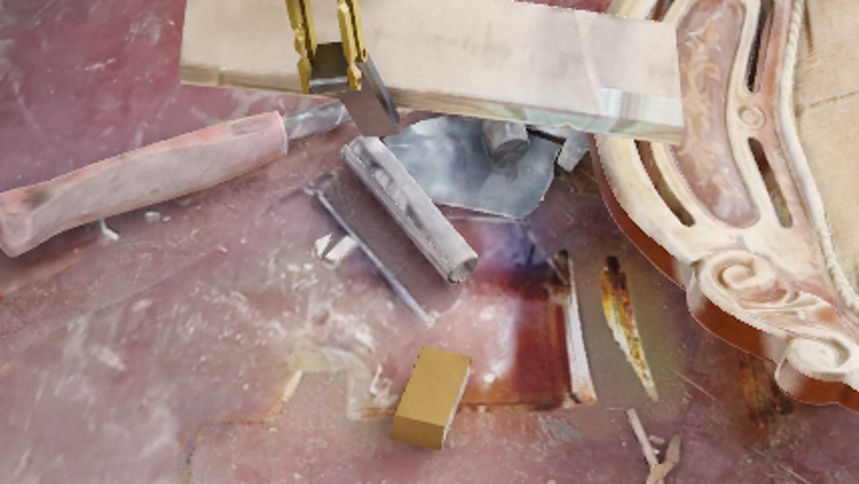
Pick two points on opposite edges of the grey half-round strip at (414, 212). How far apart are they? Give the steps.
Actual span ≈ 11.3 cm
Opposite edges: (353, 139), (469, 277)
Span in the image = sqrt((469 - 353)^2 + (277 - 139)^2) = 180 px
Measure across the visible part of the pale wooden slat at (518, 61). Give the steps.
Actual span ≈ 7.2 cm
Opposite edges: (510, 122), (527, 2)
Span in the image = sqrt((527 - 510)^2 + (122 - 2)^2) = 121 px
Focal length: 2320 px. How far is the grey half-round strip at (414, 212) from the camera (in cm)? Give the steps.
Distance from the camera = focal length * actual span / span in the image = 2320 * 11.3 / 180 = 145.6 cm
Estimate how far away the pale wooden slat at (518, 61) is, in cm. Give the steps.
Distance from the camera = focal length * actual span / span in the image = 2320 * 7.2 / 121 = 138.0 cm
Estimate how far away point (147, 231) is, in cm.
144.1
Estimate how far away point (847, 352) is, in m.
1.26
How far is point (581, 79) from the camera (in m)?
1.30
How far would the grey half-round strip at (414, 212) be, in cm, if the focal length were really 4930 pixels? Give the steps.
Distance from the camera = focal length * actual span / span in the image = 4930 * 11.3 / 180 = 309.5 cm
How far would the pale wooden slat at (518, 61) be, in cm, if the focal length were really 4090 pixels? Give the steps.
Distance from the camera = focal length * actual span / span in the image = 4090 * 7.2 / 121 = 243.4 cm
